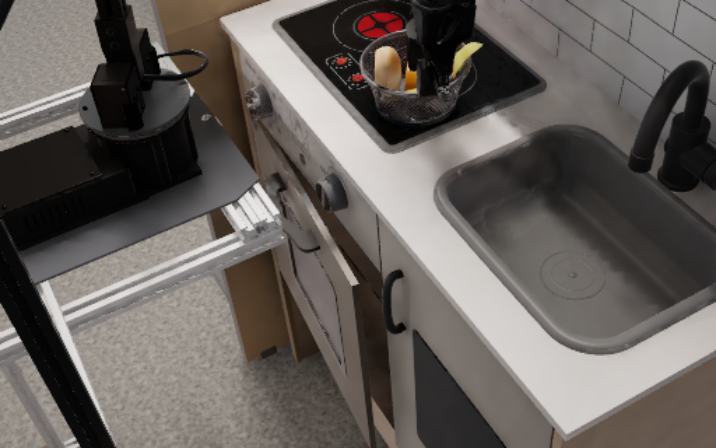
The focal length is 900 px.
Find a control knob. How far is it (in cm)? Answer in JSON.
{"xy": [259, 104], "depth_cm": 103.2}
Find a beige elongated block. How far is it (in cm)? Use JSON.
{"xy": [390, 79], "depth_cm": 84.9}
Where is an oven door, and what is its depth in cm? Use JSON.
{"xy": [313, 256], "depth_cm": 105.3}
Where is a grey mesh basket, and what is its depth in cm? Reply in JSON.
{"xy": [441, 109], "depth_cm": 90.7}
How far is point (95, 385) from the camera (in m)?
1.54
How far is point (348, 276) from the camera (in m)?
0.93
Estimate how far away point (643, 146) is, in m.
0.70
